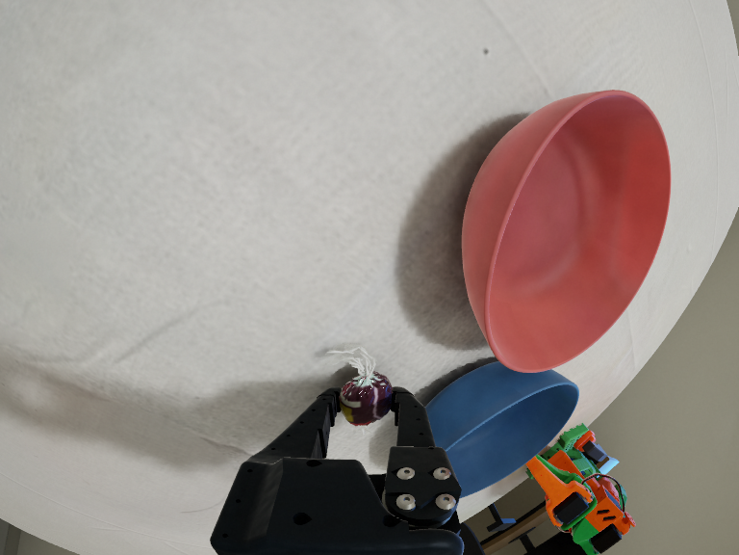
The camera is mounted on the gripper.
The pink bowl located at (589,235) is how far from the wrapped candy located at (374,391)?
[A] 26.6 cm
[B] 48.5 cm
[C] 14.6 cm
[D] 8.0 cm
C
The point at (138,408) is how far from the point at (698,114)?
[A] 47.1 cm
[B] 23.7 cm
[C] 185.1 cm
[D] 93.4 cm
A
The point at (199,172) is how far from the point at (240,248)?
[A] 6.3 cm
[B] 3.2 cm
B
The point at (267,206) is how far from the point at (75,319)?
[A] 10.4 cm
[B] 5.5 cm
A
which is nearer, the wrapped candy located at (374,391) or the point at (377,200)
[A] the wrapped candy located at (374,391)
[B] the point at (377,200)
B
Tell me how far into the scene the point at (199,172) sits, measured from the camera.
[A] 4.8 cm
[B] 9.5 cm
B
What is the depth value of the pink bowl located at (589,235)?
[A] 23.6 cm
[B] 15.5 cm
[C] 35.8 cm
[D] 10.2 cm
B
